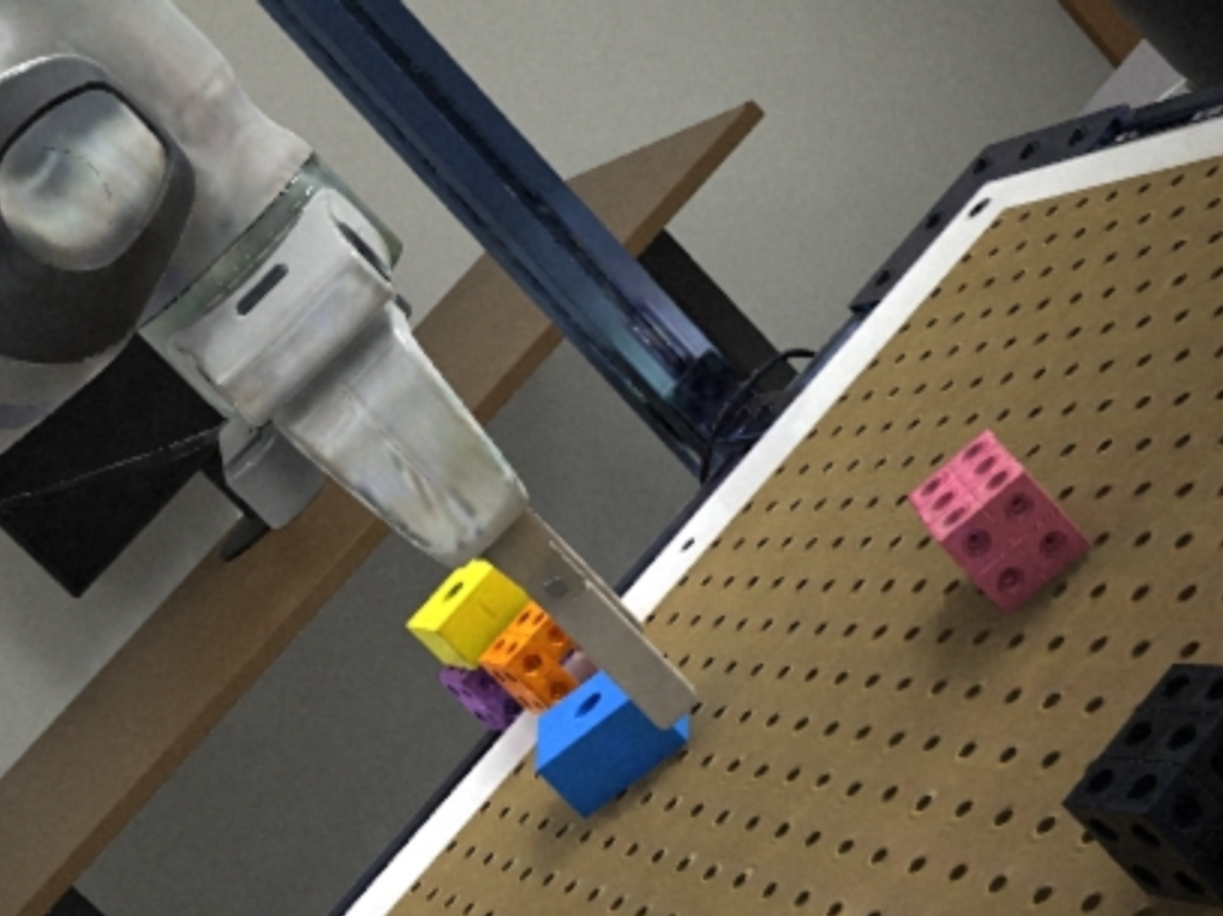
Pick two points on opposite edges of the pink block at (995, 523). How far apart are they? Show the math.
Physical span ≈ 4.0 cm
Opposite edges: (955, 559), (1039, 486)
Span in the image = √((1039 − 955)² + (559 − 486)²) = 111 px
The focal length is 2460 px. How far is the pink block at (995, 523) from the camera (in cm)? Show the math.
Distance from the camera = focal length × physical span / span in the image = 2460 × 4.0 / 111 = 88.6 cm
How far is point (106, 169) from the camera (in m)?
0.76
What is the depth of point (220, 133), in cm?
81.8
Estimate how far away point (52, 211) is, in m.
0.75
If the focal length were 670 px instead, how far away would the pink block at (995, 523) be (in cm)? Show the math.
Distance from the camera = focal length × physical span / span in the image = 670 × 4.0 / 111 = 24.1 cm
